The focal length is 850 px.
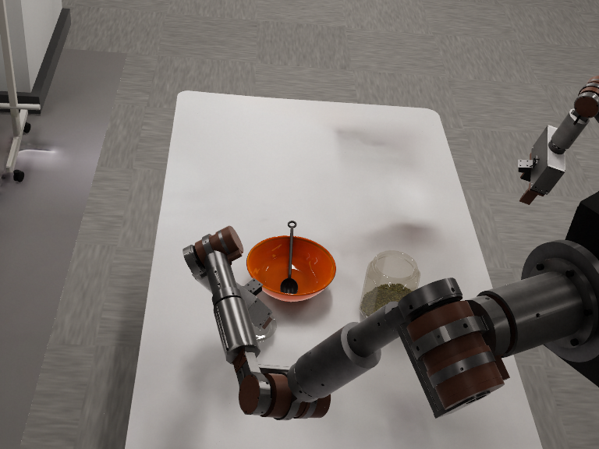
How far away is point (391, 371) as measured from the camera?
5.818 ft

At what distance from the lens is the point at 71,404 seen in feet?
8.44

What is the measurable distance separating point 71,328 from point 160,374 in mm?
1206

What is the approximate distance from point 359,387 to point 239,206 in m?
0.63

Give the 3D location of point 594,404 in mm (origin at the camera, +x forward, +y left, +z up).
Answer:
(2782, -964, -587)

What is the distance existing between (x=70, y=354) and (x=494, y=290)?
6.207 feet

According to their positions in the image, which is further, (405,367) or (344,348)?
(405,367)

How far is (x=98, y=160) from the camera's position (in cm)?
356.8

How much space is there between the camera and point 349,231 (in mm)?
2126

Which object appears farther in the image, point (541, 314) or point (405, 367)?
point (405, 367)

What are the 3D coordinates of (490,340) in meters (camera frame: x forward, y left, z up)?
(1.117, -0.251, -0.152)

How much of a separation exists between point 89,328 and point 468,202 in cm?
166.6

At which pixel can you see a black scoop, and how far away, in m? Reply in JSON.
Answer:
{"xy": [292, 288], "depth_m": 1.911}

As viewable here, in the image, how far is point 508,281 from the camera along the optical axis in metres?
3.22

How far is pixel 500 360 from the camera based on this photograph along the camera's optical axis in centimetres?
112.7

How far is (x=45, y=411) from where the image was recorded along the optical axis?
100.07 inches

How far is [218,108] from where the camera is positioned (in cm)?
251.8

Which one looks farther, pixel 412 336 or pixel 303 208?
pixel 303 208
